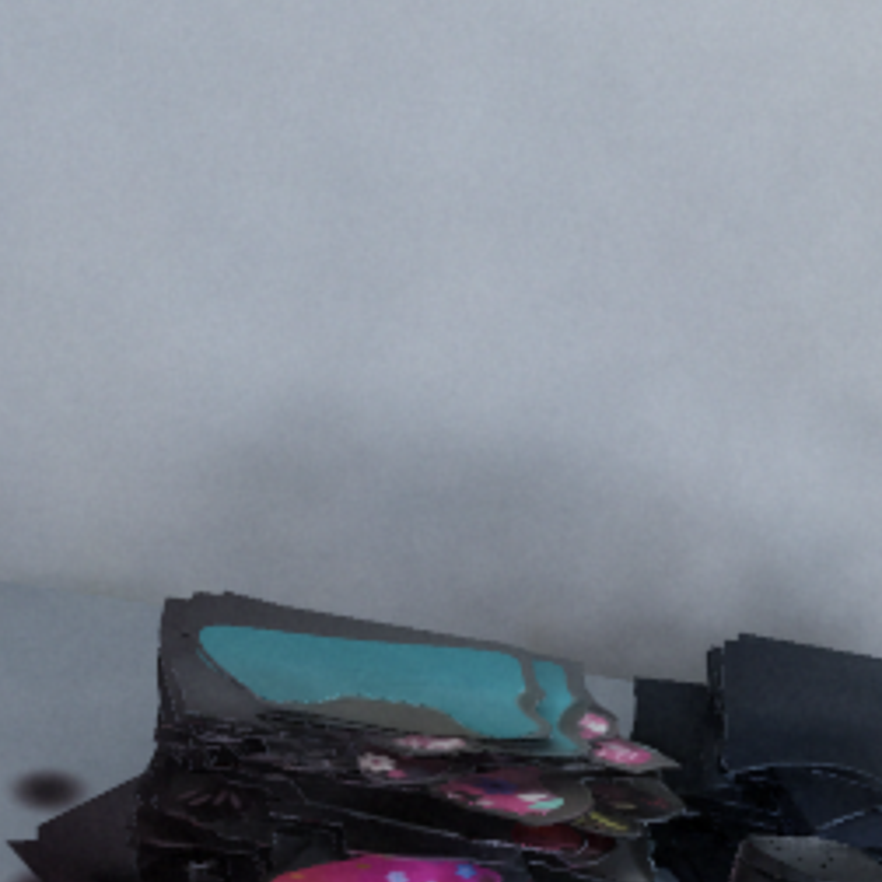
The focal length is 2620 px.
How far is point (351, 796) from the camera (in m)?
1.902
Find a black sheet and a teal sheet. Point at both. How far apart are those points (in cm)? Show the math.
Black sheet: at (796, 687), depth ~ 214.0 cm
Teal sheet: at (491, 701), depth ~ 200.3 cm
Offset across the image ~ 25.7 cm
Depth offset = 214.0 - 200.3 = 13.7 cm
Total distance = sqrt(offset across the image**2 + depth offset**2) = sqrt(25.7**2 + 13.7**2) = 29.1 cm
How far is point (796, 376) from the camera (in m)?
2.260
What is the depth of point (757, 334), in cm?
225.1
